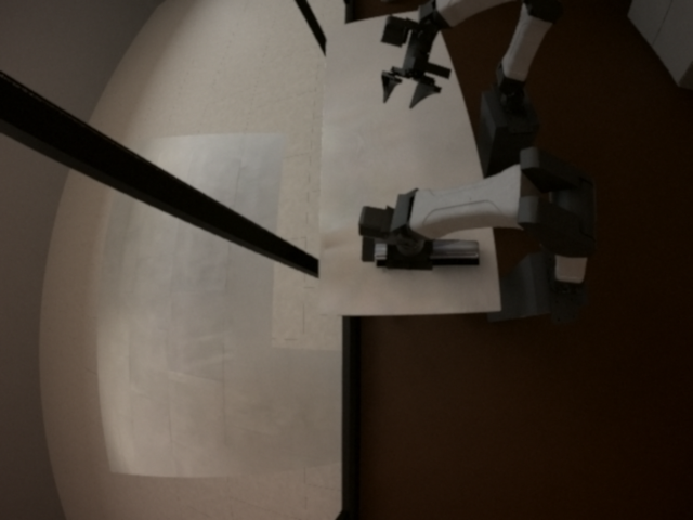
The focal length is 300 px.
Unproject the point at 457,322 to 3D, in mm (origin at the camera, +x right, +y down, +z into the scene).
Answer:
(534, 299, 1370)

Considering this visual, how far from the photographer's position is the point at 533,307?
611 mm

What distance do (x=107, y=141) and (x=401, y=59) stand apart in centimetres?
95.7

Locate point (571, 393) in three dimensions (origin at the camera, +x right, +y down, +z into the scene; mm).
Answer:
(1101, 656, 1097)

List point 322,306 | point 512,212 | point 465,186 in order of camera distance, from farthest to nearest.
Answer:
point 322,306
point 465,186
point 512,212

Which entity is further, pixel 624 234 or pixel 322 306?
pixel 624 234

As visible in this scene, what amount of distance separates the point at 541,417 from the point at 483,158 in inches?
48.38

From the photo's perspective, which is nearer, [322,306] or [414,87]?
[322,306]

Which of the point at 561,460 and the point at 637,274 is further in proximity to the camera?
the point at 637,274

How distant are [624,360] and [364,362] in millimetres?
1402

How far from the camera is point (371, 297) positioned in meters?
0.754

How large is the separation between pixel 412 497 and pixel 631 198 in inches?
80.49

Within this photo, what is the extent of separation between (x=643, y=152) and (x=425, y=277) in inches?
73.86

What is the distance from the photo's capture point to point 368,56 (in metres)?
0.948

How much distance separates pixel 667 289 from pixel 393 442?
1.745 metres

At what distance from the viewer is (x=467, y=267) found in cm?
69.6

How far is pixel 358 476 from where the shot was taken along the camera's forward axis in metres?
1.321

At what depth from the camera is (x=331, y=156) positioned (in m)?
0.886

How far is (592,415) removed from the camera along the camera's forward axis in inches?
40.22

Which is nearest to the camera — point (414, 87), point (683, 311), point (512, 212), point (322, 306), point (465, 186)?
point (512, 212)

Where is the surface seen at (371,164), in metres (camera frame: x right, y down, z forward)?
(0.073, -0.275, 0.838)

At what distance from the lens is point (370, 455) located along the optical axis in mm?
1337

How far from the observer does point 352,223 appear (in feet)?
2.674
